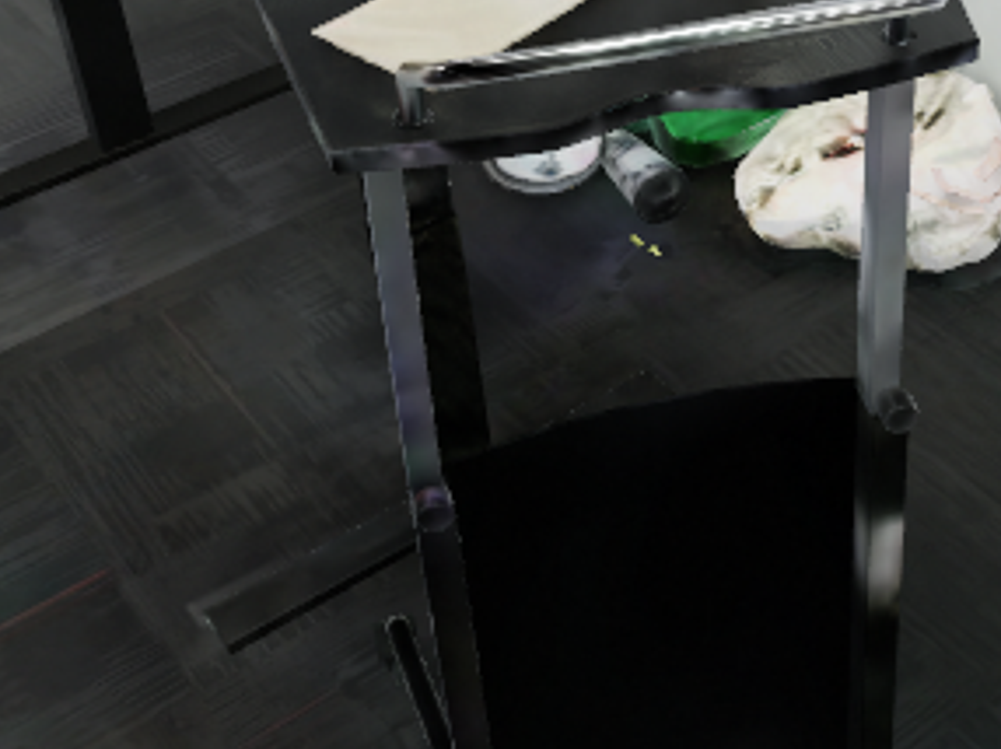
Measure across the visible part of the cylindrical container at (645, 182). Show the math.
Physical size ≈ 15.7 cm
Edges: (598, 147), (682, 210)
Size in the image = √((682 - 598)² + (210 - 147)²) = 105 px
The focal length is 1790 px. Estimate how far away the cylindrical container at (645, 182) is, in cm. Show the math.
Depth = focal length × physical size / size in the image = 1790 × 15.7 / 105 = 267.6 cm
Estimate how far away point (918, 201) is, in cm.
234.2
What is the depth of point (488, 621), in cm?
135.2
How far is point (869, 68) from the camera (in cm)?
102.9
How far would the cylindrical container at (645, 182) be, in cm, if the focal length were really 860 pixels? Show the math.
Depth = focal length × physical size / size in the image = 860 × 15.7 / 105 = 128.6 cm
